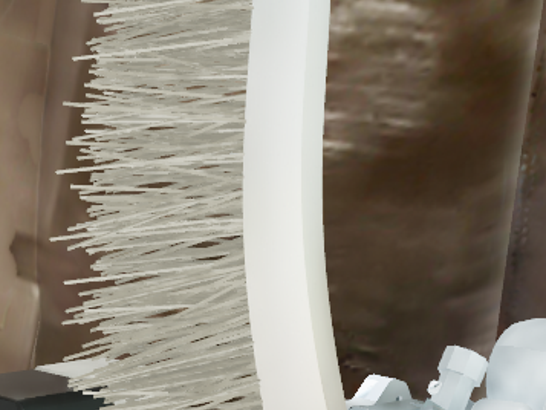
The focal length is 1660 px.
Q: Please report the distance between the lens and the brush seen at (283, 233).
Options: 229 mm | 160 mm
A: 229 mm
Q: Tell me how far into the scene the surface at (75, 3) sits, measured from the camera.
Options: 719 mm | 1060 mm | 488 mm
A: 488 mm
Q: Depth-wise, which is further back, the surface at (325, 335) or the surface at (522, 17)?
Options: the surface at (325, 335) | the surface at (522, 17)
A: the surface at (522, 17)
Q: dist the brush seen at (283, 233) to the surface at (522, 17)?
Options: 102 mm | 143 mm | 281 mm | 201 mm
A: 281 mm
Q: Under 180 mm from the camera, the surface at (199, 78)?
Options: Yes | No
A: No
